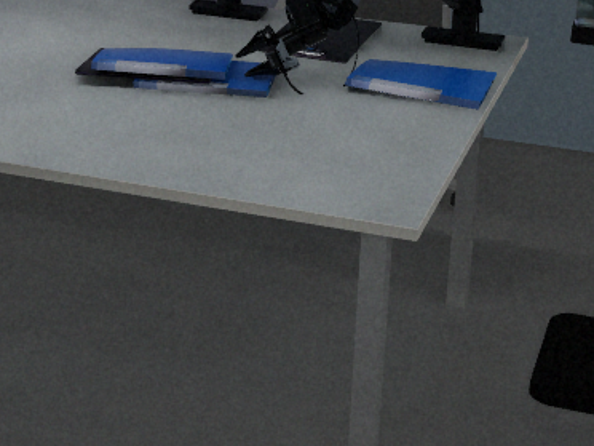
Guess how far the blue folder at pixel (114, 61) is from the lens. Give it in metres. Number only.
3.26
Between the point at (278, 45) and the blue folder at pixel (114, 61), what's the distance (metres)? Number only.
0.38
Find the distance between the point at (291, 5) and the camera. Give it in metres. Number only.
3.21
